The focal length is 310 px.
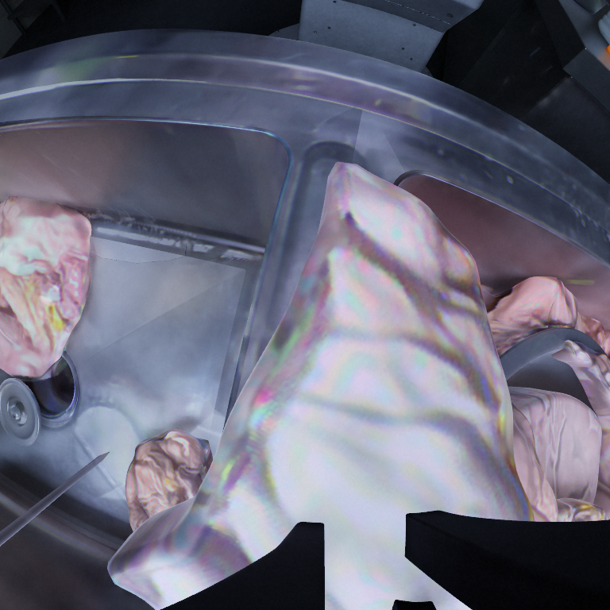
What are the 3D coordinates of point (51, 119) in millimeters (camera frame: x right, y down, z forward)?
(-144, -105, 112)

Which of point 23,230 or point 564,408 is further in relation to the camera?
point 23,230

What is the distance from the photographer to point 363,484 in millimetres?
52

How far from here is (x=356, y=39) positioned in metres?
0.305

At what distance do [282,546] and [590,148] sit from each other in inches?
28.02

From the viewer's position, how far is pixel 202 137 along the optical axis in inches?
5.11

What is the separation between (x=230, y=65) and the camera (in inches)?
4.79

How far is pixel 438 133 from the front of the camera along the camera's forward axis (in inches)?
5.16

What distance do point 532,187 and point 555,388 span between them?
0.244m

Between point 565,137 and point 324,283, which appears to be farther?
point 565,137

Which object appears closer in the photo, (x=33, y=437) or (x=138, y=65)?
(x=138, y=65)

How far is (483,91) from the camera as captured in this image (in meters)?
0.570

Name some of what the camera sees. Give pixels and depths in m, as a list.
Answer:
- drain stopper (12,412): 0.241 m

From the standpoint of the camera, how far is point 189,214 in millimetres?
247

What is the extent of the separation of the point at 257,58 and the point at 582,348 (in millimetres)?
309

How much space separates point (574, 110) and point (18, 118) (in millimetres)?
701

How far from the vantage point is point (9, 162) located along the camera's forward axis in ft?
0.531

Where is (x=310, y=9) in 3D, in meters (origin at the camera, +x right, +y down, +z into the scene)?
(0.007, -0.373, 0.267)
